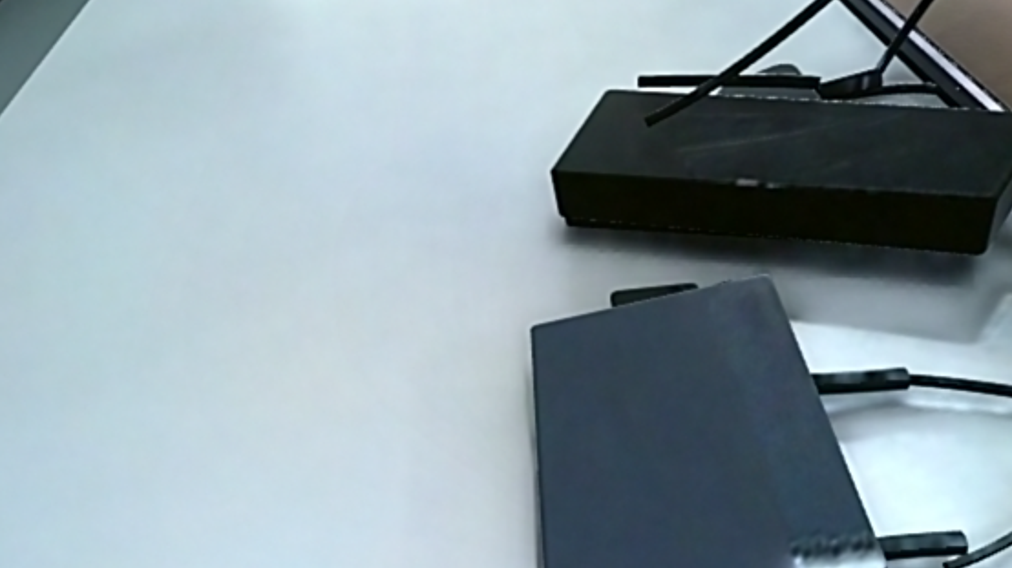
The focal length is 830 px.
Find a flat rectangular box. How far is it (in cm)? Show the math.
Pixel: (726, 521)
Edges: (539, 484), (838, 443)
Apparent size = √((838 - 539)² + (484 - 443)²) = 302 px
Physical size ≈ 10.7 cm
Distance from the camera = focal length · physical size / apparent size = 830 · 10.7 / 302 = 29.4 cm
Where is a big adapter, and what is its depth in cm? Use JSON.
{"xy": [930, 185], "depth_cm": 35.0}
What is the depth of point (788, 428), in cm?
30.1
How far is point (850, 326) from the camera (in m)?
0.371
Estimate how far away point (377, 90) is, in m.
0.671
